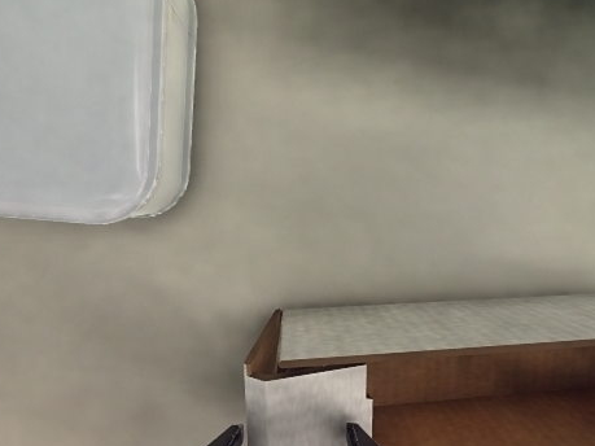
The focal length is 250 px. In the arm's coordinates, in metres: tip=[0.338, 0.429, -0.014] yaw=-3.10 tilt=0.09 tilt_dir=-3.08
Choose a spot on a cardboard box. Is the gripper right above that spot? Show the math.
Cardboard box: pixel (552, 390)
Where the gripper would land: (293, 361)
Error right in the picture: about 0.128 m
Error up in the picture: about -0.021 m
Picture right, in the arm's axes = (cos(yaw), sin(yaw)) = (cos(-3.10), sin(-3.10)) = (-0.999, -0.042)
Picture up, in the arm's axes = (-sin(yaw), cos(yaw)) = (0.042, -0.999)
Move = error right * picture right + error up * picture up = 0.128 * (-0.999, -0.042) + (-0.021) * (0.042, -0.999) = (-0.129, 0.016) m
New position = tip + move = (0.338, 0.429) + (-0.129, 0.016) = (0.209, 0.445) m
Distance to move = sqrt((-0.129)^2 + 0.016^2) = 0.130 m
Lined up (within 0.02 m)? 0.130 >= 0.02, so no
